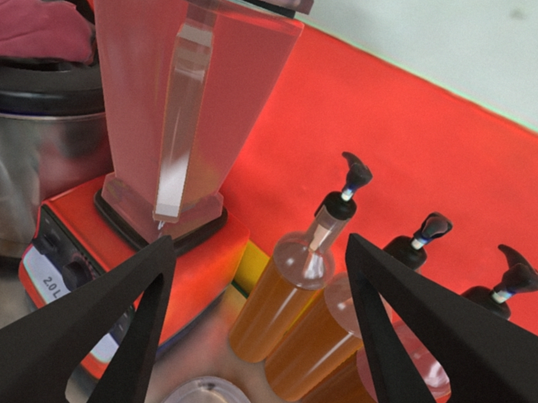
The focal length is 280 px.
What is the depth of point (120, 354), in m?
0.088
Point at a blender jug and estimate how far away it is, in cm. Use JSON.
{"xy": [183, 75], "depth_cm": 14.4}
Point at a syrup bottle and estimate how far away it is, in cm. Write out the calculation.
Position in the image: (297, 279)
Edge pixels: (270, 258), (316, 293)
Apparent span = √((316 - 270)² + (293 - 258)²) = 58 px
Real span ≈ 6.3 cm
Depth = focal length · real span / apparent span = 280 · 6.3 / 58 = 30.4 cm
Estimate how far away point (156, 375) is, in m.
0.352
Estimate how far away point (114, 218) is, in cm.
29.9
